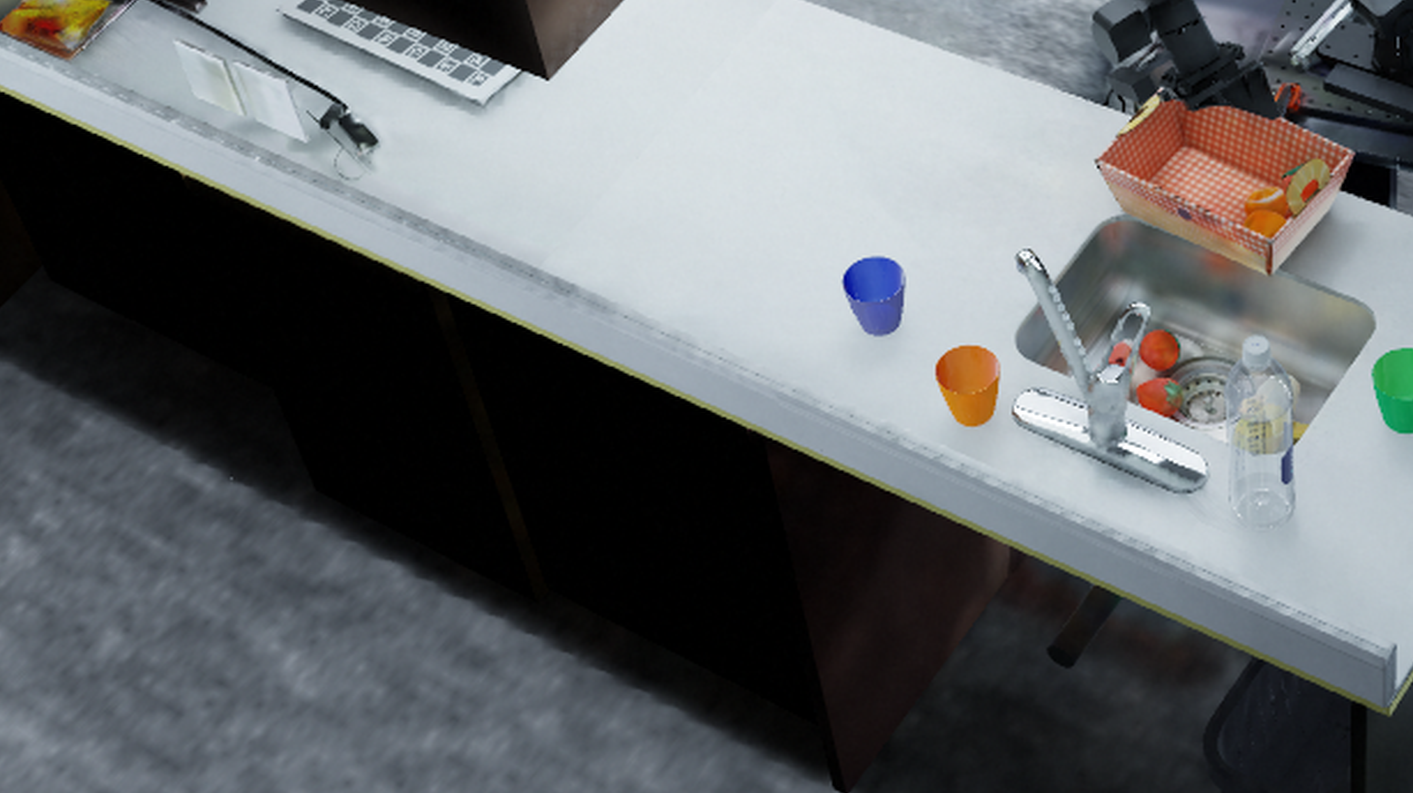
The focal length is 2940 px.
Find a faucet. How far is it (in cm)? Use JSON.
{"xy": [1043, 416], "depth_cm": 349.0}
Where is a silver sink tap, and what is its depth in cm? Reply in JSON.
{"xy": [1054, 305], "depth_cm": 345.3}
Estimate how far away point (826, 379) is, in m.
3.61
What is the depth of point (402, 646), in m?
4.55
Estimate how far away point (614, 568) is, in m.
4.23
